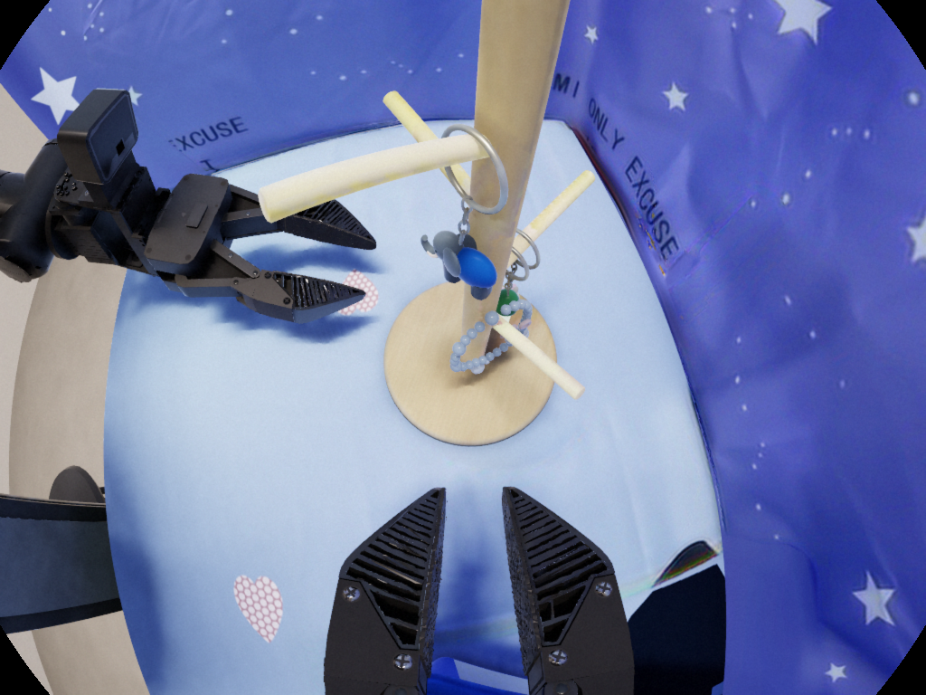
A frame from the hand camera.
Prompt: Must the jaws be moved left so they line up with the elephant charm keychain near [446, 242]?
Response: yes

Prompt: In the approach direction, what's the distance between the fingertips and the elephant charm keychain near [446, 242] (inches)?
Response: Approximately 1.6 inches.

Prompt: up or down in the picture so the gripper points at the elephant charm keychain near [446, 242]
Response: Camera frame says up.

